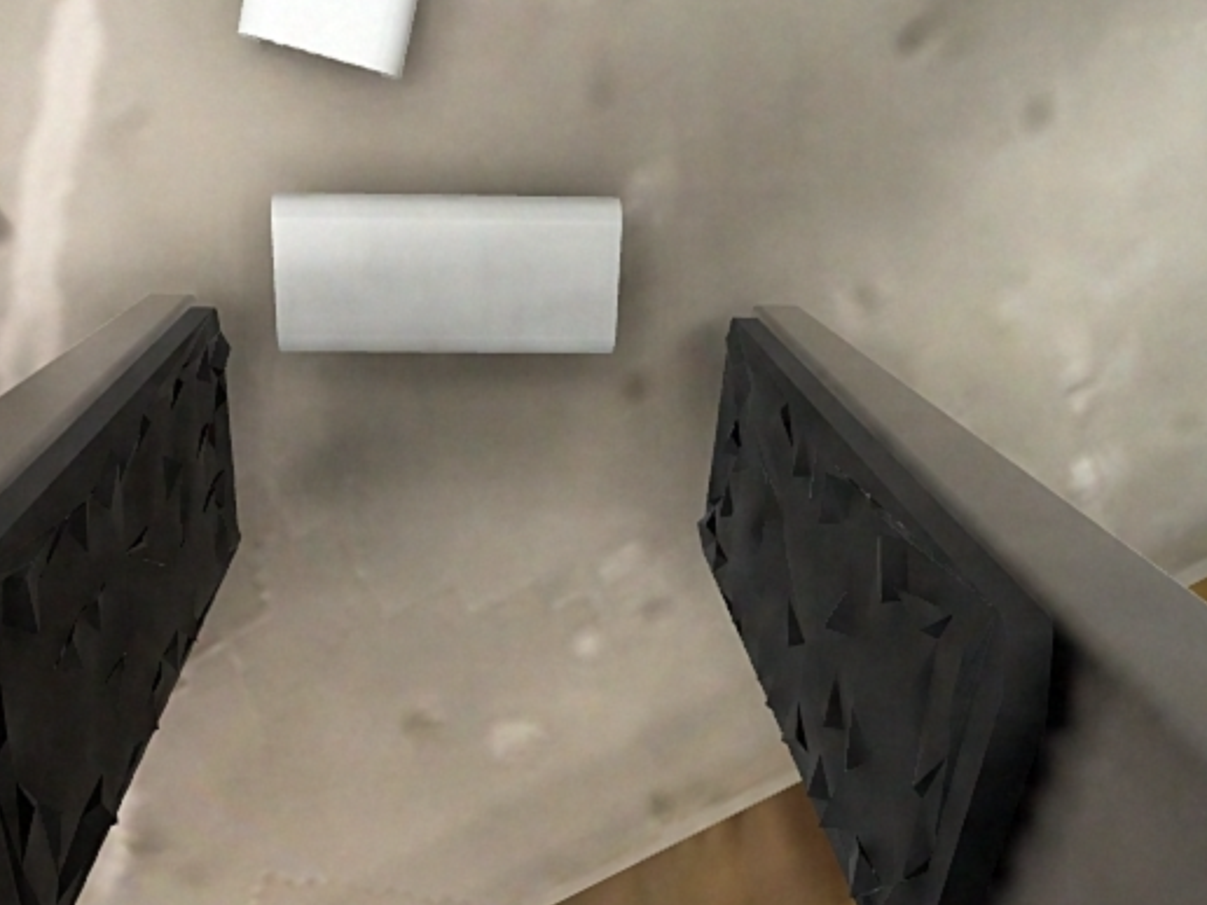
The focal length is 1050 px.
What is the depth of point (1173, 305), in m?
0.11
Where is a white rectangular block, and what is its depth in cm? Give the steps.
Position in the image: (436, 260)
Edges: (273, 271), (619, 276)
Size in pixels = √((619 − 273)² + (276 − 271)²) = 346 px
Real size ≈ 3.2 cm
Distance = focal length × real size / size in pixels = 1050 × 3.2 / 346 = 9.7 cm
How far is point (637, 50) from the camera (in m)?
0.10
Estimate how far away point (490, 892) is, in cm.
12.5
